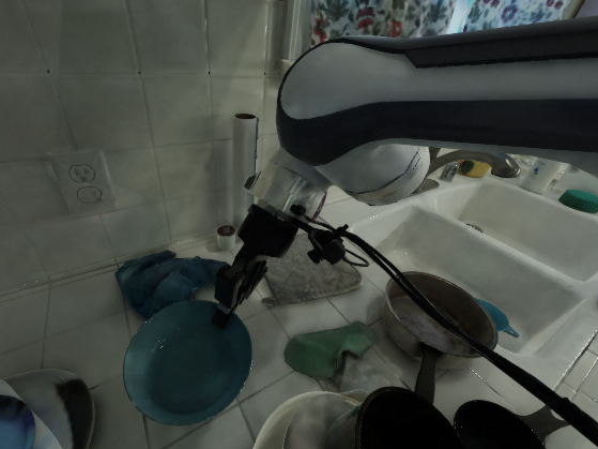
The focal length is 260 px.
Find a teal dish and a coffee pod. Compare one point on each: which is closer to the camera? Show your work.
Teal dish: pixel (196, 385), depth: about 31.5 cm
Coffee pod: pixel (224, 237), depth: about 56.5 cm
Comparison: 31.5 < 56.5
Answer: teal dish
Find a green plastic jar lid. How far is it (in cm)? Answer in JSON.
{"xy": [588, 205], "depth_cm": 84.6}
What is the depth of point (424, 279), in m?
0.496
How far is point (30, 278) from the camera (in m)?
0.482
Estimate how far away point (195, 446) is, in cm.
31.1
